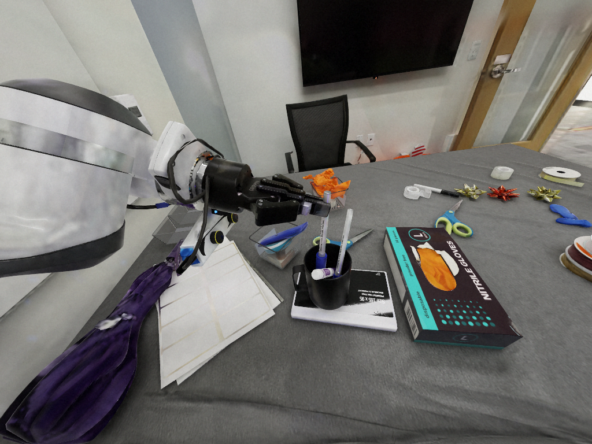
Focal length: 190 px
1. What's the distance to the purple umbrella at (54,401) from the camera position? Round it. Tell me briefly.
Close to 25 centimetres.
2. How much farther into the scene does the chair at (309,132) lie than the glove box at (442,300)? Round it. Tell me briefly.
by 112 centimetres
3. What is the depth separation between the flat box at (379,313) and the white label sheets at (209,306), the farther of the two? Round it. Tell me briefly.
Looks like 7 centimetres.
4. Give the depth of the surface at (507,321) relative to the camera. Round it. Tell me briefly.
Somewhere near 29 centimetres.
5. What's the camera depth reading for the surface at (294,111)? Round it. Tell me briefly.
About 139 centimetres.
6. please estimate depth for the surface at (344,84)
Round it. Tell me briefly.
Its depth is about 171 centimetres.
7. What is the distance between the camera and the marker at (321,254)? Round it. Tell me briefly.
Maybe 33 centimetres.
